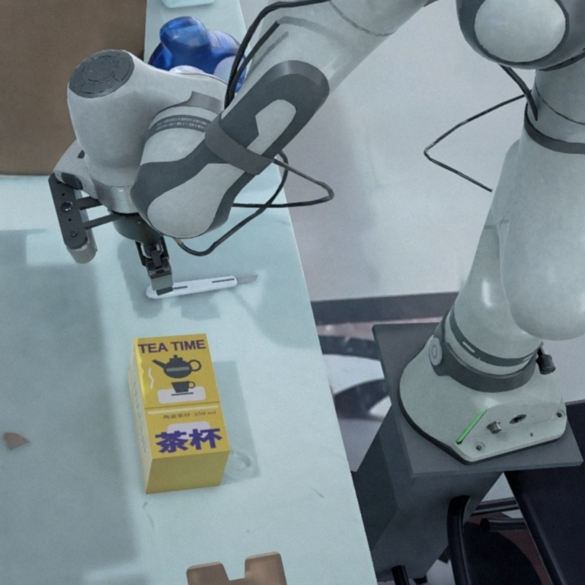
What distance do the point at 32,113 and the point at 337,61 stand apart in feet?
1.92

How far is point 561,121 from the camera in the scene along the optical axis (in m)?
0.90

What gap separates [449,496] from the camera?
4.779ft

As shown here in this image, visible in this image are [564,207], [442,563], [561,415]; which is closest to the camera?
[564,207]

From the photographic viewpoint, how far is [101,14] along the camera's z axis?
1.24 m

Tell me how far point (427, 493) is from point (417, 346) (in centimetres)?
21.9

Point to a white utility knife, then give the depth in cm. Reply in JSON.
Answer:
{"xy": [214, 282], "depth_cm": 136.7}

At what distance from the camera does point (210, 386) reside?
1174 millimetres

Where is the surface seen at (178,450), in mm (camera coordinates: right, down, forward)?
(-125, 174, 1116)

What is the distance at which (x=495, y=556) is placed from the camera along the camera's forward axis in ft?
5.82

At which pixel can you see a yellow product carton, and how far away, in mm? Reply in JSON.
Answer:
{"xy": [169, 425], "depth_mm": 1132}

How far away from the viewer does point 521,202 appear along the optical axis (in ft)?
3.22

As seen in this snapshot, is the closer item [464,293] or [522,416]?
[464,293]

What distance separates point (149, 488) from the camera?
1.16 meters

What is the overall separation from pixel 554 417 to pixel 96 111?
0.71 meters

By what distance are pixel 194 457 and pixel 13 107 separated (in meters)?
0.53

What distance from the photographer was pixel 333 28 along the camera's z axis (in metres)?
0.86

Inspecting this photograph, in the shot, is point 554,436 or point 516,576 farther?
point 516,576

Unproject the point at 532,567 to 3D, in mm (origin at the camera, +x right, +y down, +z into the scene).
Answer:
(420, 483, 1774)
